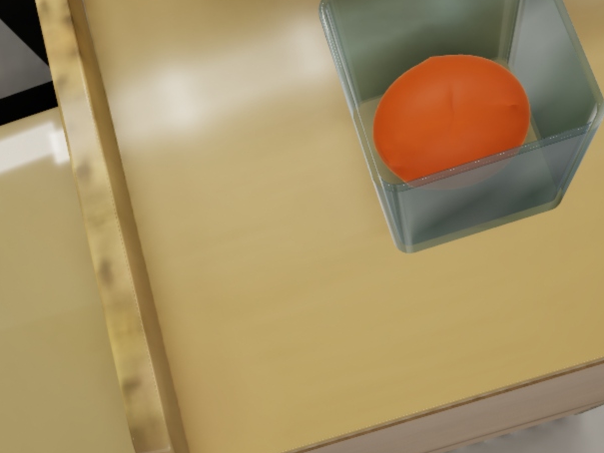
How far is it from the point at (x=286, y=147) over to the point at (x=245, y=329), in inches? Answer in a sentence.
The distance from the point at (x=286, y=147) to the point at (x=245, y=329) is 2.5 inches.
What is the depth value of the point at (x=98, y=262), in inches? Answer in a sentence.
The point at (x=98, y=262) lies at roughly 11.5 inches from the camera.
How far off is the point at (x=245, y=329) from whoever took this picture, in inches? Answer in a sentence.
As far as I can tell, the point at (x=245, y=329) is 11.7 inches from the camera.
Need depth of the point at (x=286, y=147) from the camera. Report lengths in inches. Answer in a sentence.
The distance between the lens and the point at (x=286, y=147) is 12.3 inches.
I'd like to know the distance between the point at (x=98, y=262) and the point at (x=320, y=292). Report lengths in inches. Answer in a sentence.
From the point at (x=98, y=262) to the point at (x=320, y=292) it is 2.9 inches.
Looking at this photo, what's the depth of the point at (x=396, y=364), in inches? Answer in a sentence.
The point at (x=396, y=364) has a depth from the camera of 11.3 inches.
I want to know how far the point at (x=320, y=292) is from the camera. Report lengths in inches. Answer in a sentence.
The distance between the camera and the point at (x=320, y=292) comes out to 11.7 inches.
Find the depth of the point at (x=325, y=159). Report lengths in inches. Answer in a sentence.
The point at (x=325, y=159) sits 12.1 inches from the camera.
